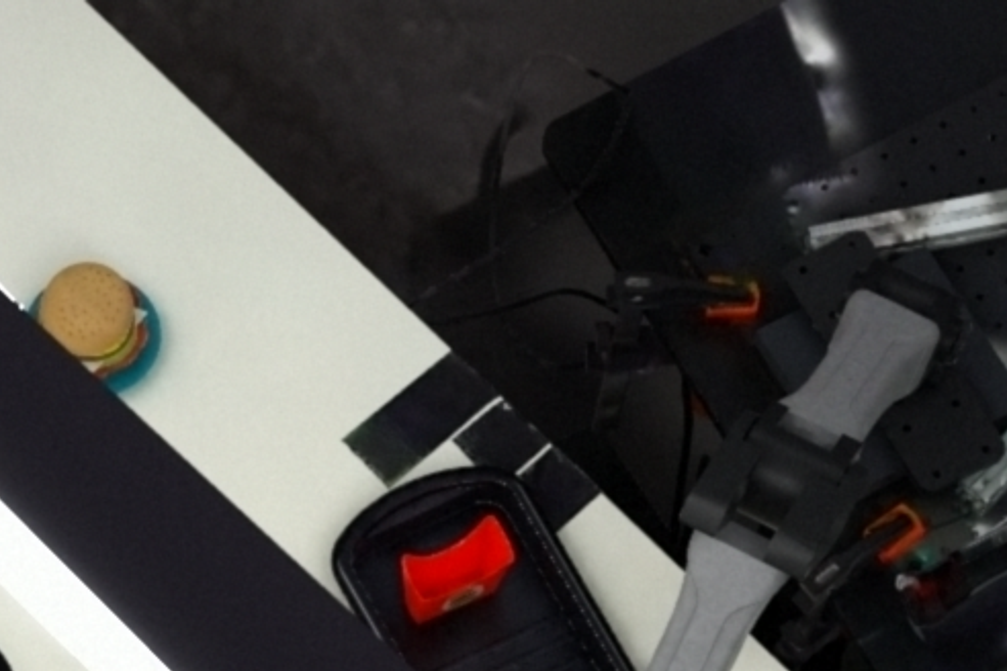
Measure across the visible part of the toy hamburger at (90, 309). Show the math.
Real span ≈ 6.5 cm
Endpoints: (55, 274), (120, 339)
Span in pixels = sqrt((120 - 55)^2 + (339 - 274)^2) = 92 px
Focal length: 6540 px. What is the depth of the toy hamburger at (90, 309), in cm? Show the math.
Distance from the camera = focal length * real span / span in pixels = 6540 * 6.5 / 92 = 462.1 cm
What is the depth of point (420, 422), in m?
4.621
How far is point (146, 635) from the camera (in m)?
2.730
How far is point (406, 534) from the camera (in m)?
4.585
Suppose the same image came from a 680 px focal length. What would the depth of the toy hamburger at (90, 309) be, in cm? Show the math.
Distance from the camera = focal length * real span / span in pixels = 680 * 6.5 / 92 = 48.0 cm
